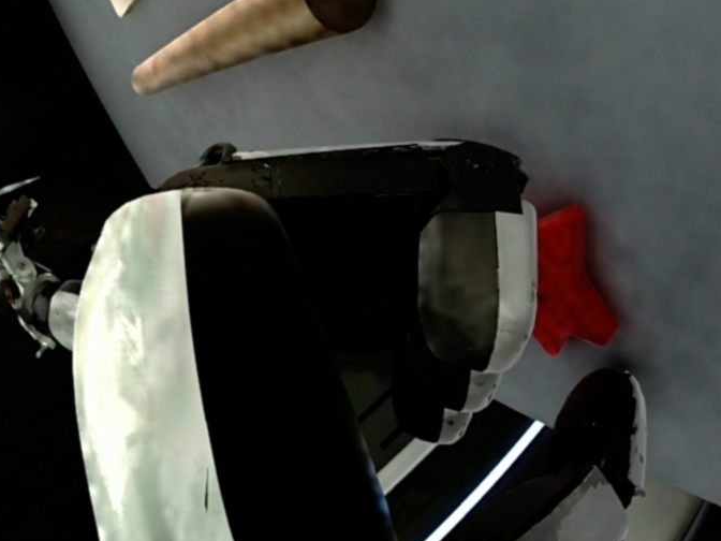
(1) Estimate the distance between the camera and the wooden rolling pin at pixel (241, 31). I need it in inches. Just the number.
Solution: 6.2
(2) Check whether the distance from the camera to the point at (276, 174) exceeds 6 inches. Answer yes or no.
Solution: No.
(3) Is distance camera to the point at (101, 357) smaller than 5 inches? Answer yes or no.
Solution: Yes.
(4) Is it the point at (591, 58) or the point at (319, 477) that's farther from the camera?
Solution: point at (591, 58)
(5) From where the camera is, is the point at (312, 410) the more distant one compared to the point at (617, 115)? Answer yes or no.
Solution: No.
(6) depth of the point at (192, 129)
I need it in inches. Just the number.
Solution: 14.8
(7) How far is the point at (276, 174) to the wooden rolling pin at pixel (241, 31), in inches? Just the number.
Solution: 3.7
